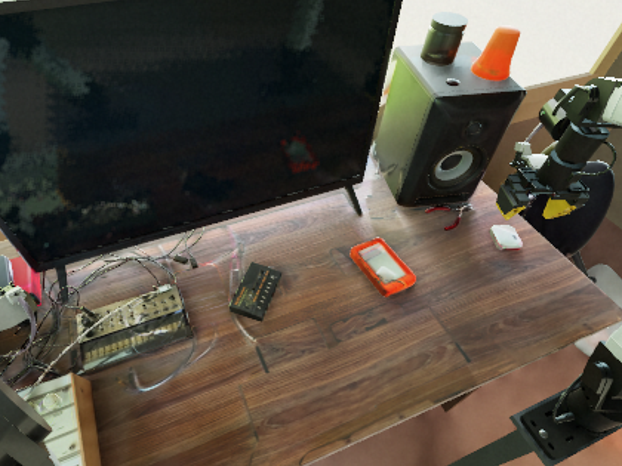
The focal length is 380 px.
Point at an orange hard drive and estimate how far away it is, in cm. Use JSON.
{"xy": [393, 271], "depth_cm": 77.8}
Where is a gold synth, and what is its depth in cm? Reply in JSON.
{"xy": [142, 332], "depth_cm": 68.3}
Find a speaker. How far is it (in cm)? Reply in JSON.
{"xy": [419, 111], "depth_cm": 76.1}
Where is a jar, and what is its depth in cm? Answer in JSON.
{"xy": [434, 53], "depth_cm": 76.1}
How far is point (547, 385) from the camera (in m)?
1.441
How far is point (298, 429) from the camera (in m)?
0.608
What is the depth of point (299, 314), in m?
0.737
